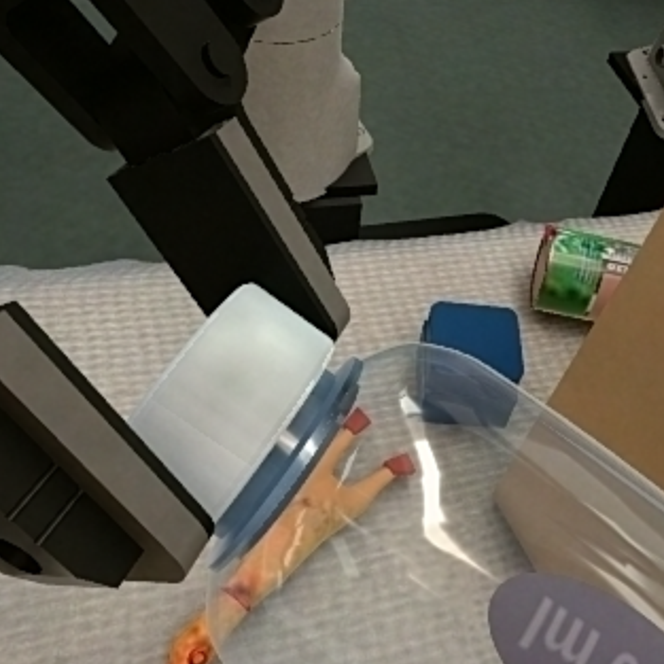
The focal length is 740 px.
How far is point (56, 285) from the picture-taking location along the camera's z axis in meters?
0.58

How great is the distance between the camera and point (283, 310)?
0.343 ft

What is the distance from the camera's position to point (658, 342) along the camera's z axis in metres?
0.30

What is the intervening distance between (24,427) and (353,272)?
52.7 cm

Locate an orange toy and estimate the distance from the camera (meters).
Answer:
(187,660), 0.398 meters

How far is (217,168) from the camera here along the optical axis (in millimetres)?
103

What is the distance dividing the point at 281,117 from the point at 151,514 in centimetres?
53.3

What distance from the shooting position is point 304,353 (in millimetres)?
99

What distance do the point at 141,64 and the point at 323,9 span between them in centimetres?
47.3

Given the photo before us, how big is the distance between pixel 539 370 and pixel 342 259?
183mm

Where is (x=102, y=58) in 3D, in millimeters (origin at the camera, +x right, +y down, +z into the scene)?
(-32, -39, 112)

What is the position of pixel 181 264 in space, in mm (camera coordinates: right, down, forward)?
(-23, -11, 119)

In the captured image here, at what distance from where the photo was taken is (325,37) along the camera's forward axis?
0.55 meters

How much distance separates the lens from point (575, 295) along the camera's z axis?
54.1cm

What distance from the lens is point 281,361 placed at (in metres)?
0.10
